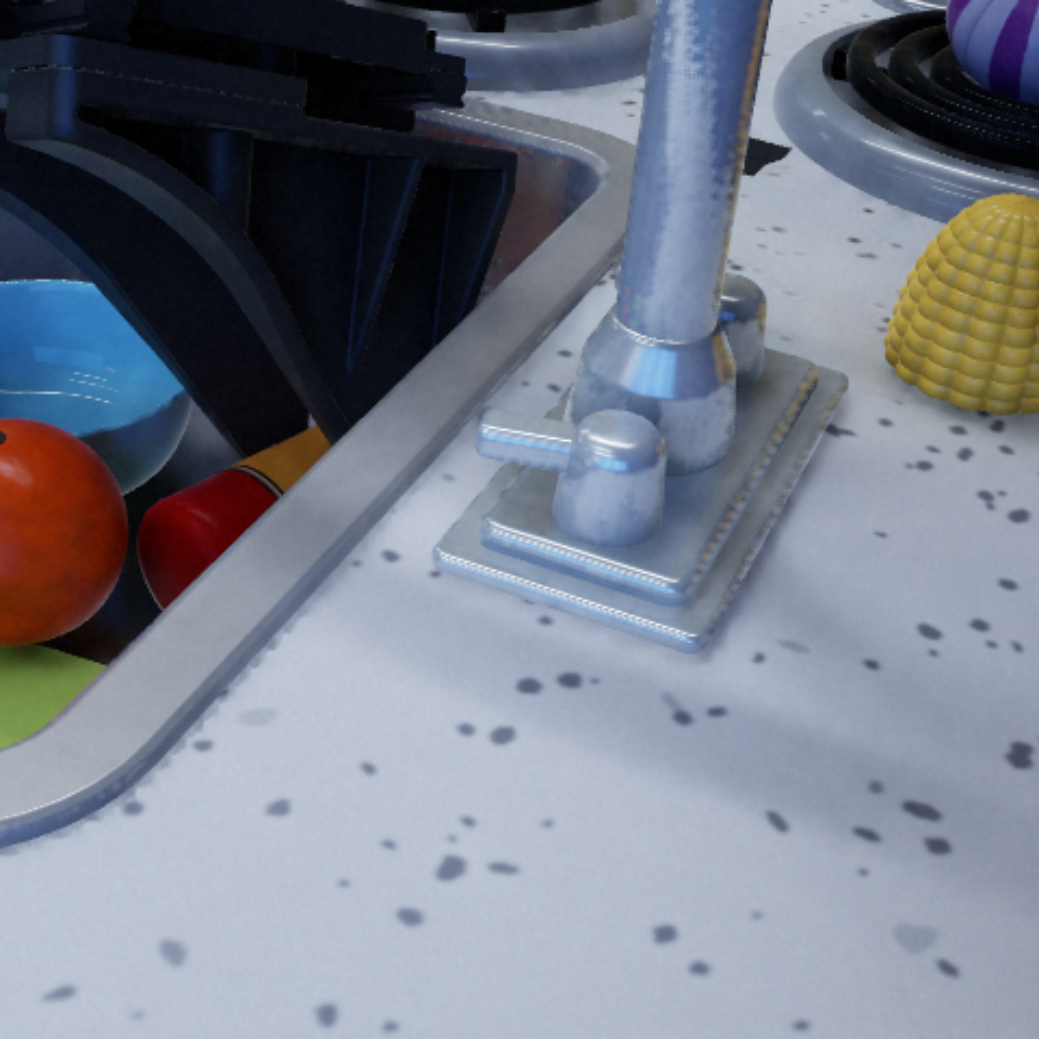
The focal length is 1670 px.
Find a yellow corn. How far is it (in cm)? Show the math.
Position in the image: (1001, 256)
Endpoints: (968, 409), (1021, 194)
Span in the image = √((1021 - 968)² + (409 - 194)²) = 221 px
Physical span ≈ 4.1 cm
Distance from the camera = focal length × physical span / span in the image = 1670 × 4.1 / 221 = 31.0 cm
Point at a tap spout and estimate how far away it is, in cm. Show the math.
Position in the image: (687, 198)
Endpoints: (634, 157), (742, 175)
Span in the image = √((742 - 634)² + (175 - 157)²) = 109 px
Physical span ≈ 1.7 cm
Distance from the camera = focal length × physical span / span in the image = 1670 × 1.7 / 109 = 26.0 cm
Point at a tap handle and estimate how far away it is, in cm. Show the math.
Position in the image: (624, 494)
Endpoints: (570, 422), (570, 534)
Span in the image = 534 - 422 = 112 px
Physical span ≈ 1.8 cm
Distance from the camera = focal length × physical span / span in the image = 1670 × 1.8 / 112 = 26.8 cm
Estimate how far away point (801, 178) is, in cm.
40.5
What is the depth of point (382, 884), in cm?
21.0
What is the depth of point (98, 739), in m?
0.22
